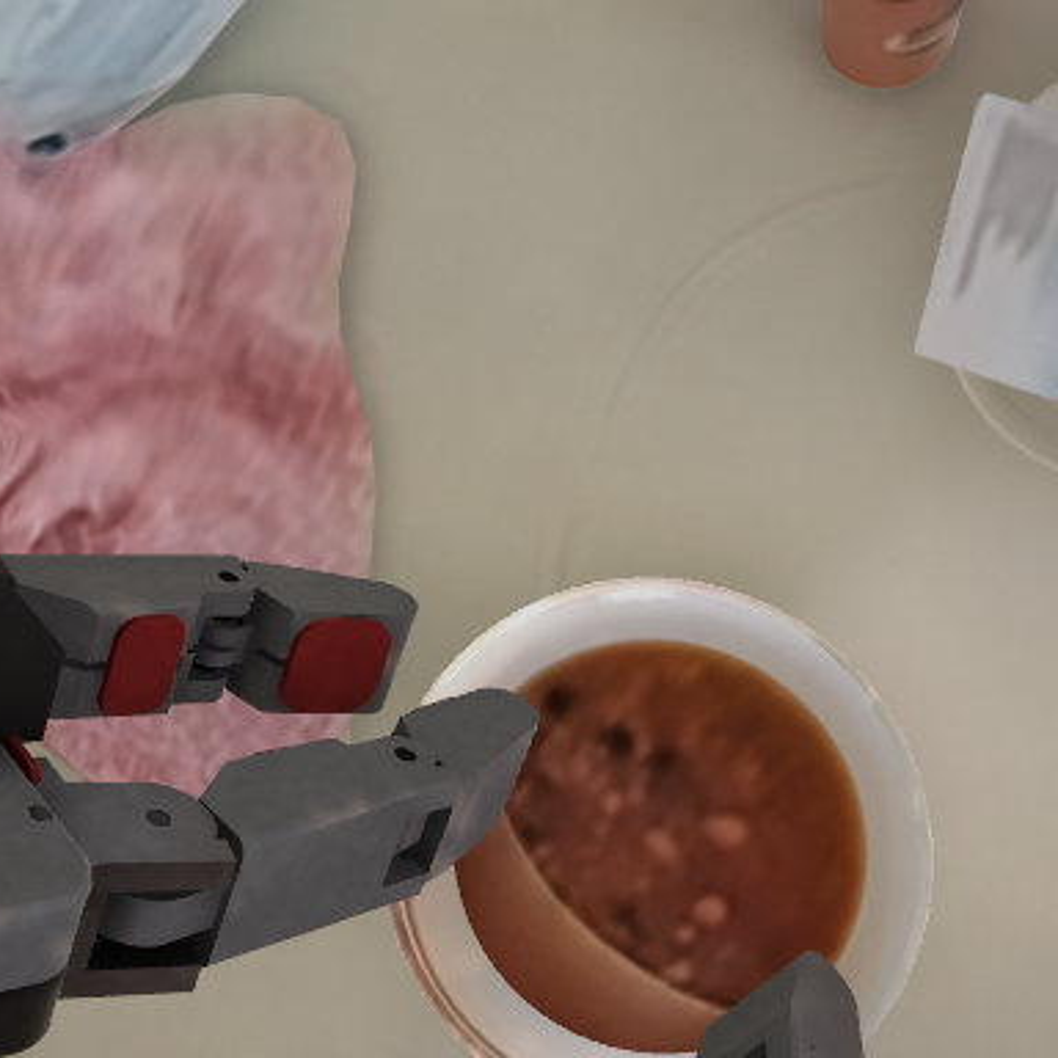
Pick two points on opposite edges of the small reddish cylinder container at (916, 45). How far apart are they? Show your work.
Real span ~ 3.9 cm
Opposite edges: (821, 45), (950, 45)
Span in pixels = 950 - 821 = 129 px
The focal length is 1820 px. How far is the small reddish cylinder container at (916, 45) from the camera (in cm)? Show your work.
Distance = focal length * real span / span in pixels = 1820 * 3.9 / 129 = 55.0 cm
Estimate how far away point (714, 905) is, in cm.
52.2
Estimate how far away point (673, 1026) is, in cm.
52.0
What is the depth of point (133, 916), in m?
0.39
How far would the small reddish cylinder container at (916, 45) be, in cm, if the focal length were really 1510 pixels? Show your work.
Distance = focal length * real span / span in pixels = 1510 * 3.9 / 129 = 45.7 cm
